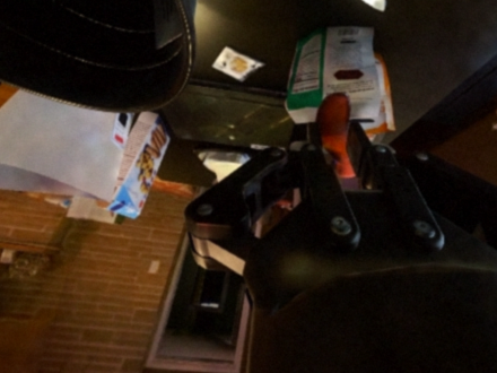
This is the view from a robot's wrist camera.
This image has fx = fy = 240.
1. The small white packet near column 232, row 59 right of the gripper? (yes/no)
No
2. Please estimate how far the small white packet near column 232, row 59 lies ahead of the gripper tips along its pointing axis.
406 mm
